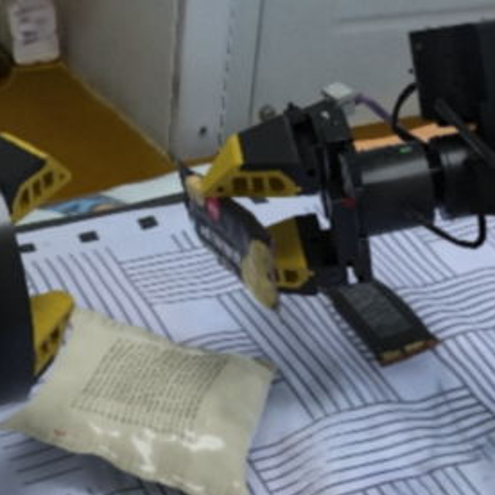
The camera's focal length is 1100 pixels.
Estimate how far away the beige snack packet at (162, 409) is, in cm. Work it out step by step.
Real span: about 14.9 cm
Edges: (46, 376), (252, 436)
Apparent span = sqrt((252 - 46)^2 + (436 - 376)^2) = 215 px
Distance from the camera = focal length * real span / apparent span = 1100 * 14.9 / 215 = 76.2 cm
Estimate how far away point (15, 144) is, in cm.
57.2
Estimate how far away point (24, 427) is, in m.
0.706
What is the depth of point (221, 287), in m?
0.927
